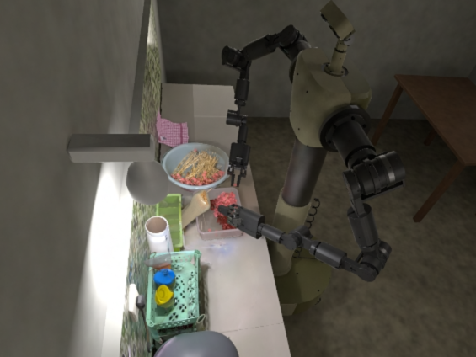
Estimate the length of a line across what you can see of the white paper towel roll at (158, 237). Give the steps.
Actual span ≈ 14.0 cm
Endpoints: (154, 216), (162, 252)
Apparent span = √((162 - 154)² + (252 - 216)²) = 37 px
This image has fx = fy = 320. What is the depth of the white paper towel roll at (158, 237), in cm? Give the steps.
Distance = focal length × actual span / apparent span = 320 × 14.0 / 37 = 121.1 cm
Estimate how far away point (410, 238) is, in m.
2.74
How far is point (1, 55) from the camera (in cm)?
39.5
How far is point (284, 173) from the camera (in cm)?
301.5
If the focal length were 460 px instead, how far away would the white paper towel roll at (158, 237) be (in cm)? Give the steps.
Distance = focal length × actual span / apparent span = 460 × 14.0 / 37 = 174.1 cm
